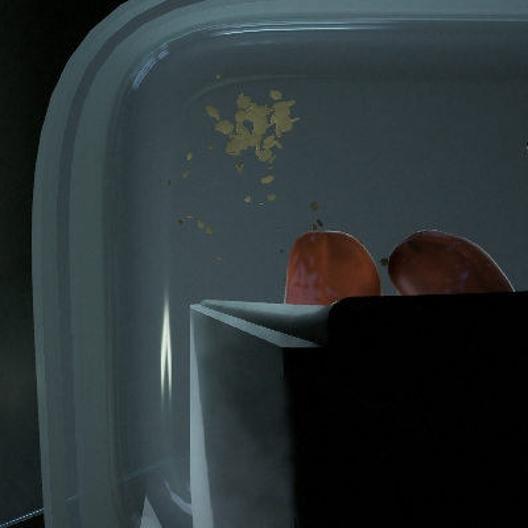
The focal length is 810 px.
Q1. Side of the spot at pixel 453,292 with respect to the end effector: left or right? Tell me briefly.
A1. Easy: right.

